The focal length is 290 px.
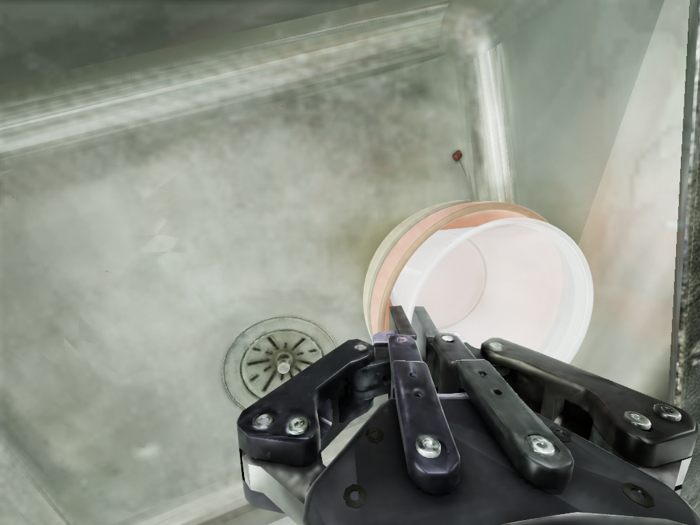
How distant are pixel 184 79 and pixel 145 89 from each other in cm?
2.7

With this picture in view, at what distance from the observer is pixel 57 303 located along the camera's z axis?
0.235 metres

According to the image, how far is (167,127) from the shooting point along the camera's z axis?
21.8 centimetres

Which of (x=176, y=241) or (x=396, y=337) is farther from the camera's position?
(x=176, y=241)

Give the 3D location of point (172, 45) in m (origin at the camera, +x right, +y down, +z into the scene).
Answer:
(-0.106, -0.130, 0.172)

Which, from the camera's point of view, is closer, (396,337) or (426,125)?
(396,337)

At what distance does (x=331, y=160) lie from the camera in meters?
0.251

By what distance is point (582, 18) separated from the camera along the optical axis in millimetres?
171

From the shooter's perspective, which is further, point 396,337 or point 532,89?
point 532,89

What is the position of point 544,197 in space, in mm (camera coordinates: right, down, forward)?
(160, -54, 237)

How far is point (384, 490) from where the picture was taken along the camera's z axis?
64 mm

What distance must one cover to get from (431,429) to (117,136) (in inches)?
10.81

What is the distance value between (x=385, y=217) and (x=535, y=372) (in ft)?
0.632

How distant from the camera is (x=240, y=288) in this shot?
26.2 centimetres

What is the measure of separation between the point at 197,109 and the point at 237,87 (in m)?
0.034

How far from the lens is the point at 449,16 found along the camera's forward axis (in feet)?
0.751

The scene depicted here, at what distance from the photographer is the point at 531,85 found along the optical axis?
0.708 ft

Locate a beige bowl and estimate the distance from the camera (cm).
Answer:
(390, 244), 19.9 cm
